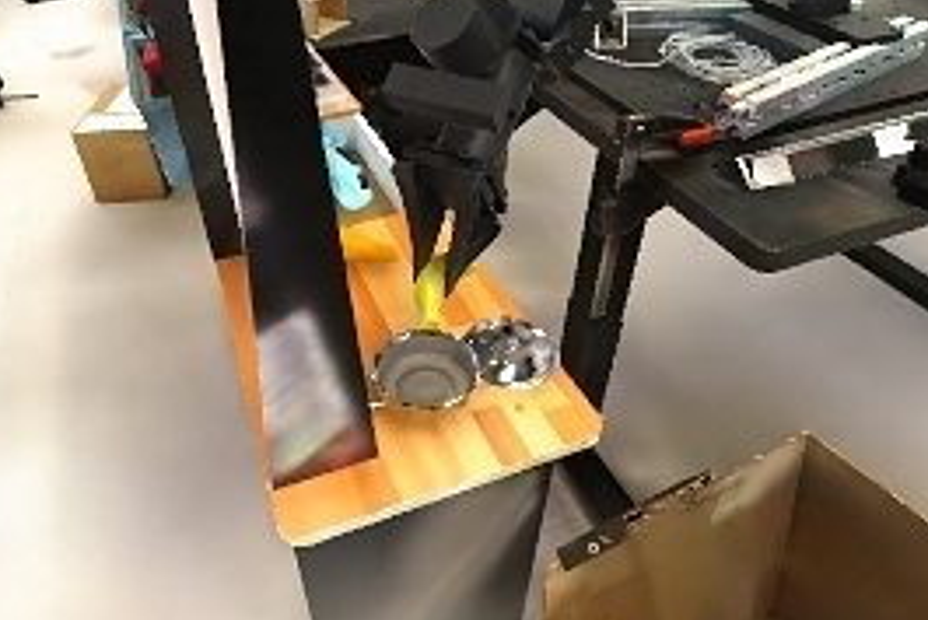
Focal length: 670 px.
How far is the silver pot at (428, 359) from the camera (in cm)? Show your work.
Actual size ≈ 9.8 cm
Edges: (375, 363), (475, 386)
Size in the image = √((475 - 375)² + (386 - 363)²) = 103 px
Distance = focal length × actual size / size in the image = 670 × 9.8 / 103 = 63.7 cm
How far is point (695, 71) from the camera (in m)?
0.792
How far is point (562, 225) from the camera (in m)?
1.818
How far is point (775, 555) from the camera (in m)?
0.936
